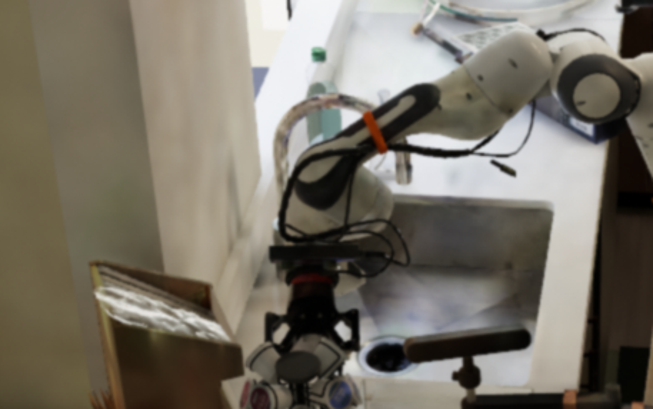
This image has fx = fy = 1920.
Tell me how far into the scene the faucet spout at (363, 105) sits, measured from the camera. A rough figure will do.
In camera coordinates, the faucet spout at (363, 105) has a depth of 3.3 m.
closer one? pixel (476, 142) / the black coffee pod carousel at (299, 366)
Pixel (476, 142) and the black coffee pod carousel at (299, 366) differ in depth, and the closer of them is the black coffee pod carousel at (299, 366).
does pixel (93, 266) sit further than 4.8 m away from the lens
Return a boolean.
false
